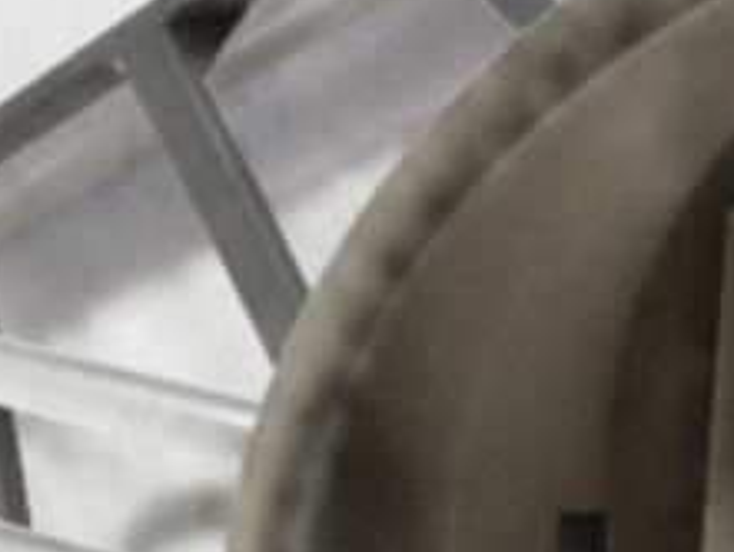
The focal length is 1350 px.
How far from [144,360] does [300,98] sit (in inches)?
4.14

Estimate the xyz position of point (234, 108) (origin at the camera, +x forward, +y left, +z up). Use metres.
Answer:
(0.303, 0.028, 0.036)

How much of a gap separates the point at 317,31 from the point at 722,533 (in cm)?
13.9

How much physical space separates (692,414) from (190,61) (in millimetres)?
112

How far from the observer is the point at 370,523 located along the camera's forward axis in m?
0.142

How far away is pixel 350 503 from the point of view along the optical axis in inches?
5.36

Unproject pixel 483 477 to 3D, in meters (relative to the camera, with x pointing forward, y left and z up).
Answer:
(0.165, -0.014, -0.025)

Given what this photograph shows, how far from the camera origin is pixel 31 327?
0.381 metres

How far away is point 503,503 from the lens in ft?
0.565

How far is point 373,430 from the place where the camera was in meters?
0.134

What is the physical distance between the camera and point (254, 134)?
31.2 cm

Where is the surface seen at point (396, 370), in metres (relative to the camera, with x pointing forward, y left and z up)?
(0.131, -0.003, -0.009)

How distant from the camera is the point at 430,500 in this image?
6.02 inches

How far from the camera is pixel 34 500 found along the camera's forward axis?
15.98 inches

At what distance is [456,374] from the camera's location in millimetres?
146
